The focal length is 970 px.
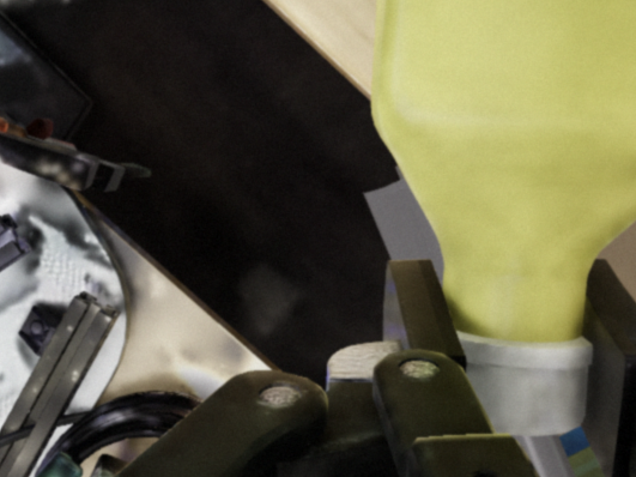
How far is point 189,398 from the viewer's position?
22.01 inches

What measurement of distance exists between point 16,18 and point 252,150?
1.219 ft

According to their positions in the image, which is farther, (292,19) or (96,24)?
(96,24)

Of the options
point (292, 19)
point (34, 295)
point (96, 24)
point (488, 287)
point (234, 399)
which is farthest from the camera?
point (96, 24)

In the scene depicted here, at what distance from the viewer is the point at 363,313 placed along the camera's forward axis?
1.380 meters

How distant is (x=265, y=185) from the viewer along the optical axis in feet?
4.459

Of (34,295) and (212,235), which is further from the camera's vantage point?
(212,235)

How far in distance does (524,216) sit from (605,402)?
0.030m

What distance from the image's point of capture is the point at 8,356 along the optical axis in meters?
0.566

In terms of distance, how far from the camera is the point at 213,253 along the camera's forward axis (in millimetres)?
1369

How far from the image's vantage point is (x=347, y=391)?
131 millimetres

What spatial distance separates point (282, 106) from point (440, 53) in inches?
48.32

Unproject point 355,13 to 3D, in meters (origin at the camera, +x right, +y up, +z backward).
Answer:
(0.012, 0.075, -0.326)

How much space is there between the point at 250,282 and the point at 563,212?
48.89 inches

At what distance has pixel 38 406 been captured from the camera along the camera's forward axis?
0.550 metres

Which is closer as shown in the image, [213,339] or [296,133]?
[213,339]

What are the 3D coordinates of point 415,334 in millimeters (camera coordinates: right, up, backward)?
(14, -14, -140)

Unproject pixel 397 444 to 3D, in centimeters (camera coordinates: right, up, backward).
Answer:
(0.9, -2.3, -11.0)

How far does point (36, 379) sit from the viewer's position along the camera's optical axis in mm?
540

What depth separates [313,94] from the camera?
1347mm

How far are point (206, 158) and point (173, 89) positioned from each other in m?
0.106

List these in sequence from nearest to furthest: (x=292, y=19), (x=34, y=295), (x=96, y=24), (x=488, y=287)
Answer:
1. (x=488, y=287)
2. (x=292, y=19)
3. (x=34, y=295)
4. (x=96, y=24)

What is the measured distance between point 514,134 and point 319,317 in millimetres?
1252
